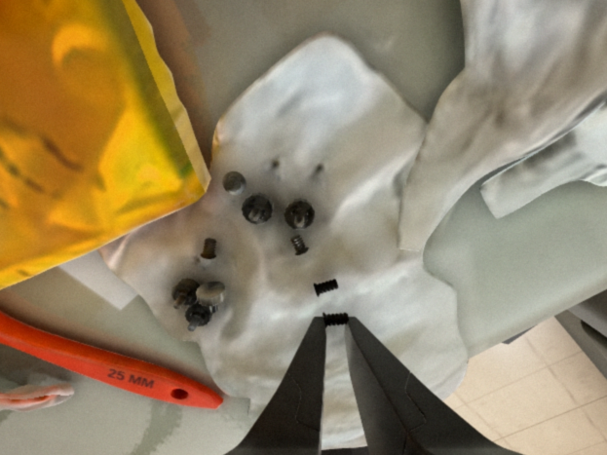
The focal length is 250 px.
1. Range to pixel (581, 116) in cm? No need to be exact. Format: JSON
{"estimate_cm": 8}
2. Give the 3D distance separating the black screw at (345, 318) and the thumb screw at (258, 211). (in cm) No need to be exact. Format: JSON
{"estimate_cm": 5}
3. Is the black screw at (345, 318) farther from the camera than the orange handled brush at (94, 368)? Format: JSON
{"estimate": false}
4. How far off is the thumb screw at (258, 211) from whoever took this picture in cm? No need to be exact. Format: JSON
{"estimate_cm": 9}
5. is pixel (251, 380) closer than 21 cm to the camera
Format: JSON
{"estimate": true}
